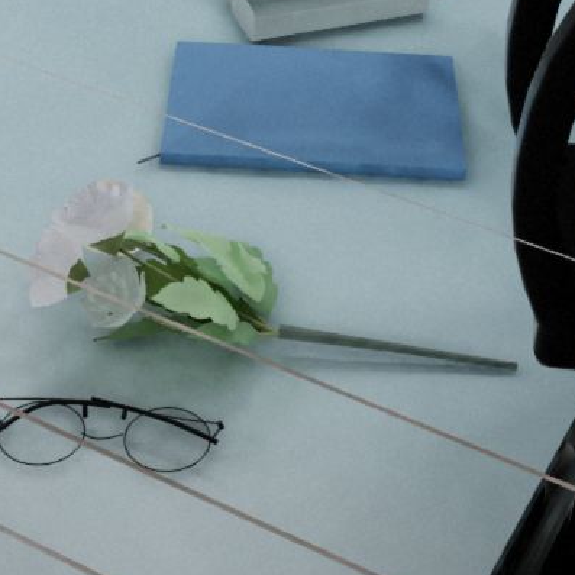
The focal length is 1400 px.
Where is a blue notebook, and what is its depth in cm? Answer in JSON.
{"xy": [229, 96], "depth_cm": 101.6}
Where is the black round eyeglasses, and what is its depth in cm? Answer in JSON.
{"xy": [174, 443], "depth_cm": 76.6}
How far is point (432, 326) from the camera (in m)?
0.856
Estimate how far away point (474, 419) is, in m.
0.798
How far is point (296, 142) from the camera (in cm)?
97.6
